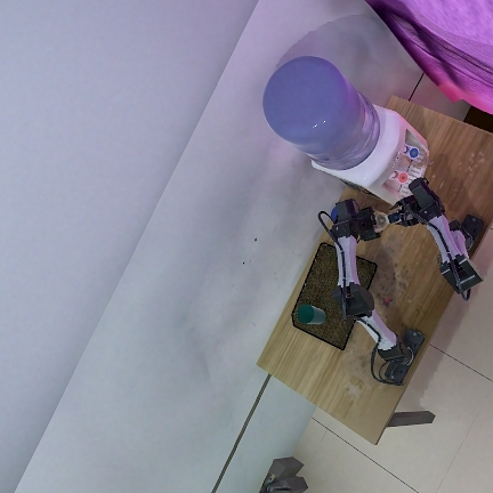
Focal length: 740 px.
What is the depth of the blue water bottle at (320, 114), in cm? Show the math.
Actual span: about 26.2 cm
Endpoints: (291, 144), (351, 84)
Span in pixels = sqrt((351 - 291)^2 + (144 - 84)^2) = 85 px
Depth = focal length * actual span / span in pixels = 740 * 26.2 / 85 = 228.1 cm
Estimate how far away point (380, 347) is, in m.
2.53
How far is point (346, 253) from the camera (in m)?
2.40
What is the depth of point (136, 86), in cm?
191.3
